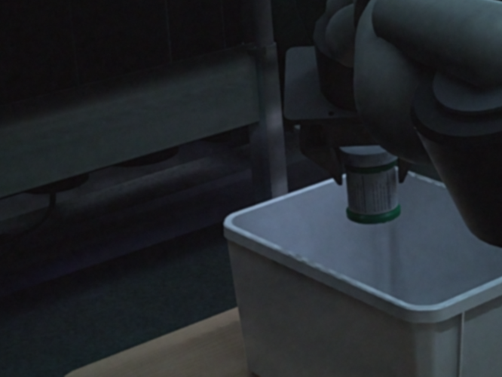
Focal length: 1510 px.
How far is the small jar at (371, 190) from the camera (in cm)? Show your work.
Actual size ≈ 4.2 cm
Edges: (370, 166), (374, 224)
Apparent size = √((374 − 370)² + (224 − 166)²) = 58 px
Distance = focal length × actual size ÷ apparent size = 1510 × 4.2 ÷ 58 = 109.3 cm
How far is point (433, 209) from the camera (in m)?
1.218
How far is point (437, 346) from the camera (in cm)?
101.2
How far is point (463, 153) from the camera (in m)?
0.588
